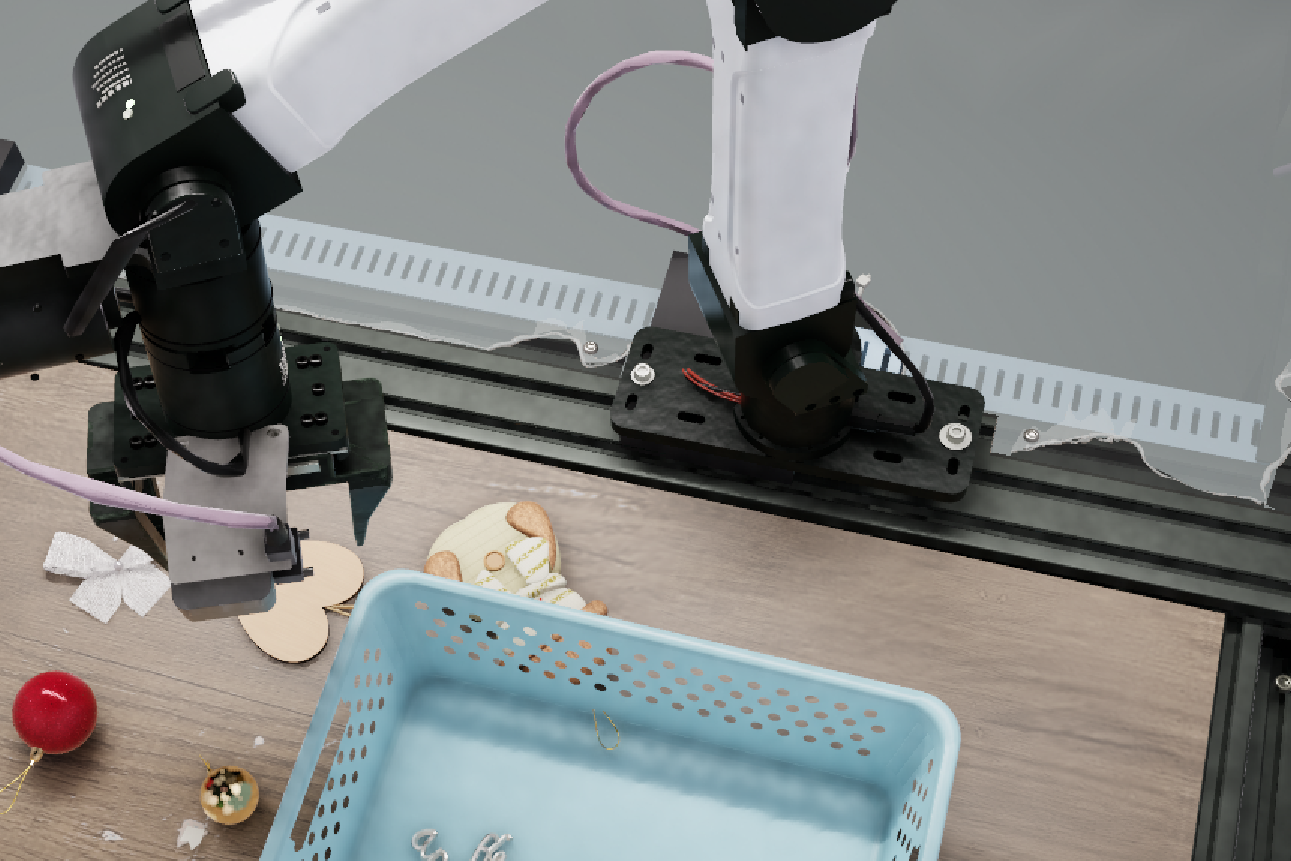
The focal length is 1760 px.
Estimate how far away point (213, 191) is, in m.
0.631
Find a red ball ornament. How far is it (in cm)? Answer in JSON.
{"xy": [56, 723], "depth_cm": 91.6}
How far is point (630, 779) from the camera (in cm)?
91.8
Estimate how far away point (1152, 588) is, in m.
0.949
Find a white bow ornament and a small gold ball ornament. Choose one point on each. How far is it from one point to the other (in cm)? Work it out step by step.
White bow ornament: pixel (132, 585), depth ≈ 99.2 cm
Small gold ball ornament: pixel (240, 791), depth ≈ 90.5 cm
Difference in the image plane ≈ 12.8 cm
Depth difference = 99.2 - 90.5 = 8.7 cm
Distance = √(difference in the image plane² + depth difference²) = √(12.8² + 8.7²) = 15.5 cm
